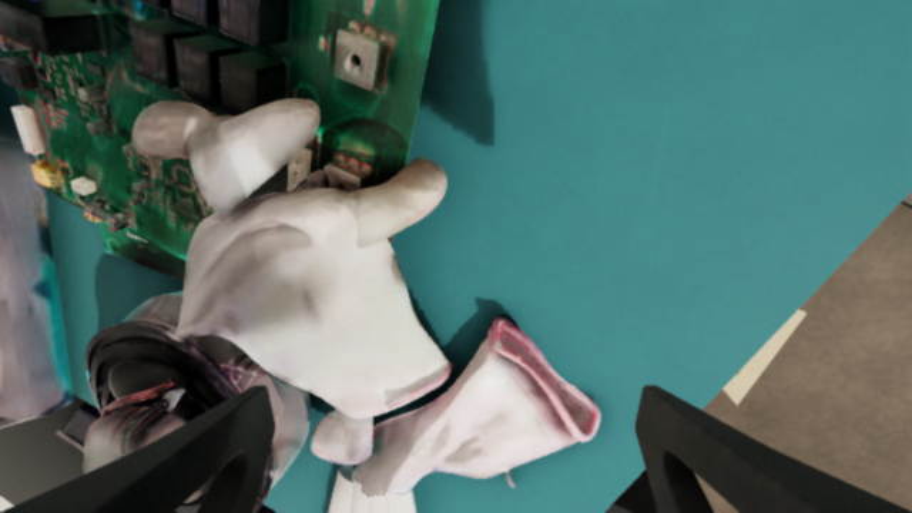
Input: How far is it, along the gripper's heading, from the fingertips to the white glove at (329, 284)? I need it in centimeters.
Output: ~6.3 centimeters
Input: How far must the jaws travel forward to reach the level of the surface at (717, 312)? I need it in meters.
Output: ~0.065 meters
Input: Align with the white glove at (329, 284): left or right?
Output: left
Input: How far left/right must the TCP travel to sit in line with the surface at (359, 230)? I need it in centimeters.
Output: left by 3.3 centimeters
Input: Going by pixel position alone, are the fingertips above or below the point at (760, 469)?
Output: above
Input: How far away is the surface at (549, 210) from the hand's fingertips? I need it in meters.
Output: ~0.098 meters
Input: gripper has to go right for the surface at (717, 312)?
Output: yep
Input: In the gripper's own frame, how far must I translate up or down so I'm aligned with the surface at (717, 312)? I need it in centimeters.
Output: down by 1.4 centimeters
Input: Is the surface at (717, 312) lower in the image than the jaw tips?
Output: nope
